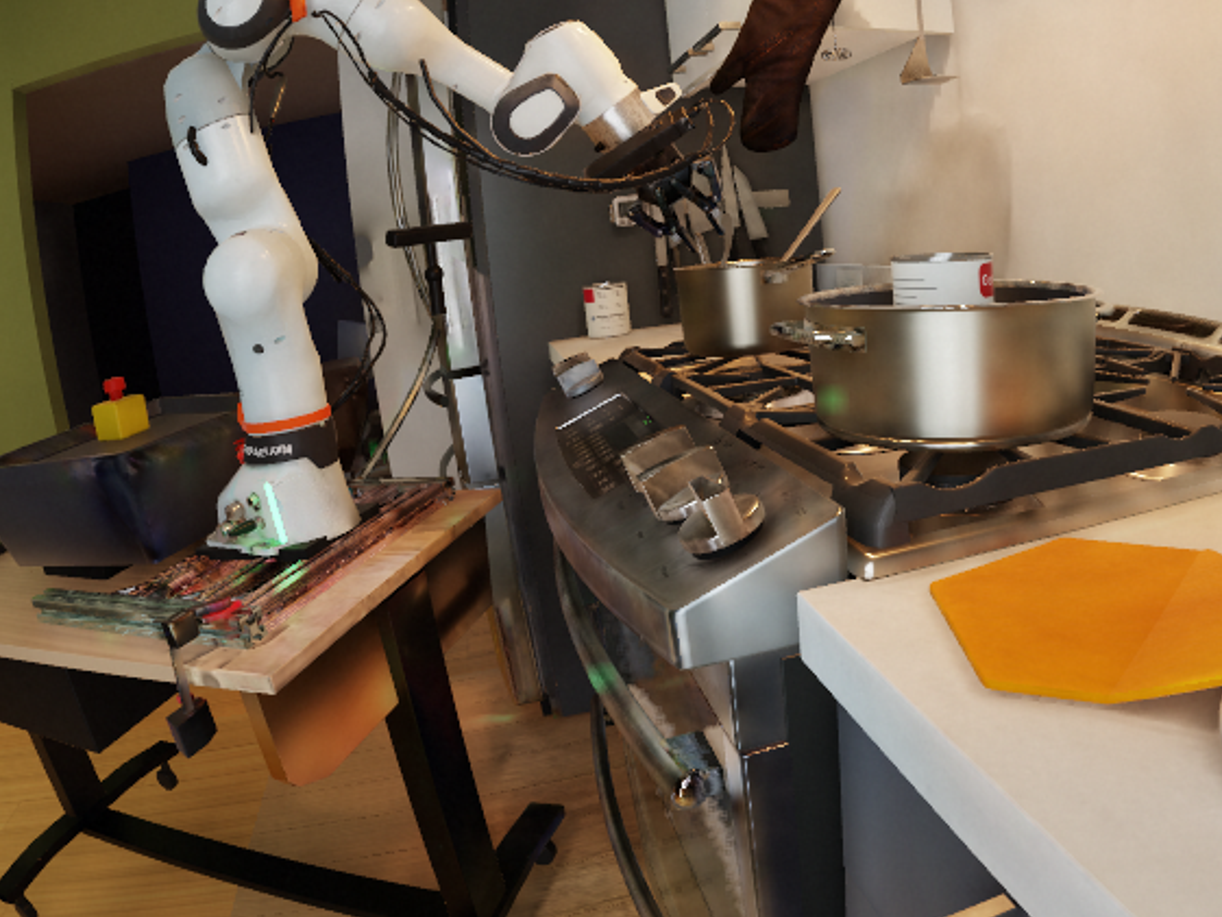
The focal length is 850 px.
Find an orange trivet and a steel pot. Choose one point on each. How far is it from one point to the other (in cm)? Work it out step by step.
Orange trivet: pixel (1164, 624), depth ≈ 35.0 cm
Steel pot: pixel (1044, 362), depth ≈ 50.1 cm
Difference in the image plane ≈ 14.2 cm
Depth difference = 50.1 - 35.0 = 15.1 cm
Distance = sqrt(difference in the image plane^2 + depth difference^2) = sqrt(14.2^2 + 15.1^2) = 20.7 cm
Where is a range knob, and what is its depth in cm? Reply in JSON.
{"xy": [741, 517], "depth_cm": 45.8}
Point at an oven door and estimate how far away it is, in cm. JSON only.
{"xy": [739, 815], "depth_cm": 50.6}
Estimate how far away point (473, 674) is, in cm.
226.3
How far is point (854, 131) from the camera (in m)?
1.624
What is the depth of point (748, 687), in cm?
46.2
